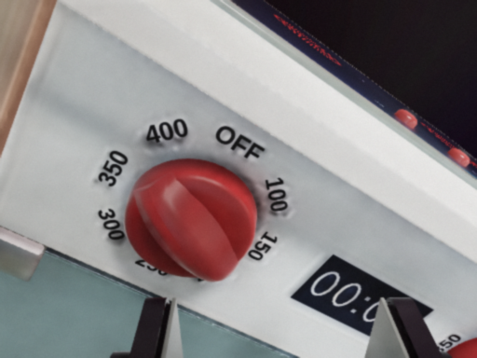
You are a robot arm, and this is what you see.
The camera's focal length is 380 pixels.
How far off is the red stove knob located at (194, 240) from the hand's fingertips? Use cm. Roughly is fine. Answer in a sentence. Measured from the fingertips, the red stove knob located at (194, 240) is 3 centimetres away.
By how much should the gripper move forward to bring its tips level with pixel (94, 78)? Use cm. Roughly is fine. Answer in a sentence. In the pointing direction, the distance still to close between the jaws and pixel (94, 78) is 3 centimetres.
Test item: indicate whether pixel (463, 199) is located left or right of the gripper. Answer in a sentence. The side of the gripper that pixel (463, 199) is on is the right.
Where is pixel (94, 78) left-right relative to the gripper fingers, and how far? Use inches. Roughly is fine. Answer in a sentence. For the fingers to line up with pixel (94, 78), the hand should shift 2 inches left.
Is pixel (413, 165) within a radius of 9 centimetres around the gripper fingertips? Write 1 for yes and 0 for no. 1
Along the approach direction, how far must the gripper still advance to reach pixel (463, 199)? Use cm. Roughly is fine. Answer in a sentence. The axial distance from the jaws to pixel (463, 199) is 3 centimetres.
